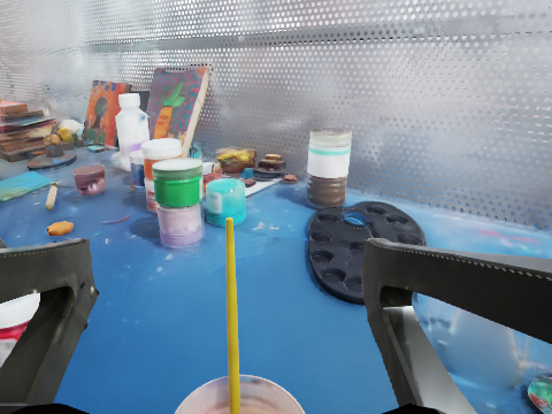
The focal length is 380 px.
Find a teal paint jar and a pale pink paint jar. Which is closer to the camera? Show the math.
Teal paint jar: pixel (228, 190), depth ≈ 53.4 cm
Pale pink paint jar: pixel (184, 219), depth ≈ 48.3 cm
Compare the depths: 48.3 < 53.4
Closer to the camera: pale pink paint jar
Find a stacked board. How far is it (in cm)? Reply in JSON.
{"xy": [38, 123], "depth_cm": 100.4}
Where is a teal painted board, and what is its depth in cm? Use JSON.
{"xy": [8, 193], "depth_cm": 67.7}
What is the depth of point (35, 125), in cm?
99.8
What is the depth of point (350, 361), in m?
0.310
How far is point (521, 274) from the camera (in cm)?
4.4
